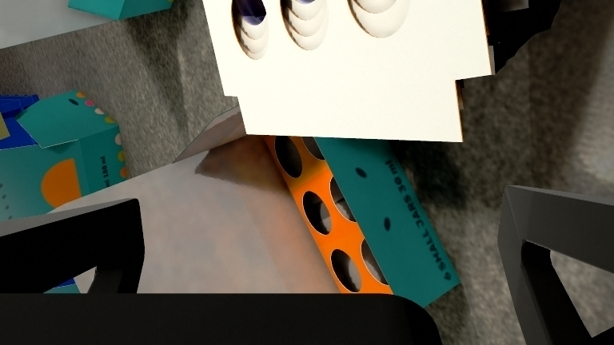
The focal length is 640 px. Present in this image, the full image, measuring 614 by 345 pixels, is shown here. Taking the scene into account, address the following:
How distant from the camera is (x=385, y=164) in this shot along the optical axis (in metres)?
0.49

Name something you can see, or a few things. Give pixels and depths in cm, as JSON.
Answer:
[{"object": "white holed insert", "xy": [353, 70], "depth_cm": 29.9}, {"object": "orange insert", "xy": [317, 170], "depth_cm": 54.9}]

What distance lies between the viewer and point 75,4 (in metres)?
0.63

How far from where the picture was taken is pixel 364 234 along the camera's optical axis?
0.46 metres

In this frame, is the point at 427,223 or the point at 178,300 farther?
the point at 427,223

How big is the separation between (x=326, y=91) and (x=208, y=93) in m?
0.40

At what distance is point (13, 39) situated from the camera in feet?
2.00

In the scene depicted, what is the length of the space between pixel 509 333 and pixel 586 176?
0.15m

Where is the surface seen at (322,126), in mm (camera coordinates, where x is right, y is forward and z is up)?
(8, 335, 24)

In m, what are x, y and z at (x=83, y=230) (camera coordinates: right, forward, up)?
(-0.037, 0.105, -0.010)

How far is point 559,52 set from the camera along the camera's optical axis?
1.190ft

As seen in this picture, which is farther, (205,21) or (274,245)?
(205,21)

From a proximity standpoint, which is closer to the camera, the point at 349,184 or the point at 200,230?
the point at 349,184

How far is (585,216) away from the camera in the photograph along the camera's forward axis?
9.9 cm

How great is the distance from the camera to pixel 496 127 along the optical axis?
0.41 m

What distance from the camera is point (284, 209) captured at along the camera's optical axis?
607 mm

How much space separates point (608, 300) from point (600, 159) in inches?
3.67

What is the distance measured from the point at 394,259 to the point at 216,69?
1.012 feet
